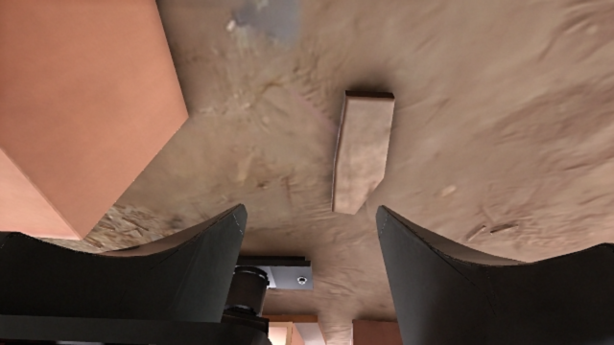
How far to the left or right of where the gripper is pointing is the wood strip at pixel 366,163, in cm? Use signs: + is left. -5.8
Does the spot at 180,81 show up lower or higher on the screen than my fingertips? higher
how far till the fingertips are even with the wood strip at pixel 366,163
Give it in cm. 10.9
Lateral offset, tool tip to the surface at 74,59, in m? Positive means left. 0.128
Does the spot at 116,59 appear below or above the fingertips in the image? above
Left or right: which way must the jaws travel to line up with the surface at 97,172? left
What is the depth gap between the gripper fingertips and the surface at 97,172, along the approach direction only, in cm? 1.6
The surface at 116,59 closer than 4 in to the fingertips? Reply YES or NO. NO
